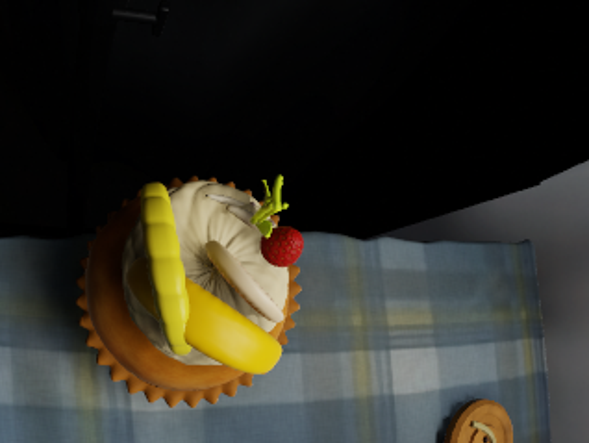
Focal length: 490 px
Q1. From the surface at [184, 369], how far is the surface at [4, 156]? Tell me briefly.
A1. Close to 90.5 cm.

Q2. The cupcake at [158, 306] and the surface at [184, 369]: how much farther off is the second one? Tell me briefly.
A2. by 2.5 cm

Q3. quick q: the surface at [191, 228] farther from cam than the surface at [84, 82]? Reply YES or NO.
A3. NO

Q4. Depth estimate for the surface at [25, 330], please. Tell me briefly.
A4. That's 15.0 cm.

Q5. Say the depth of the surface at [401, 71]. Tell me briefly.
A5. Approximately 52.3 cm.

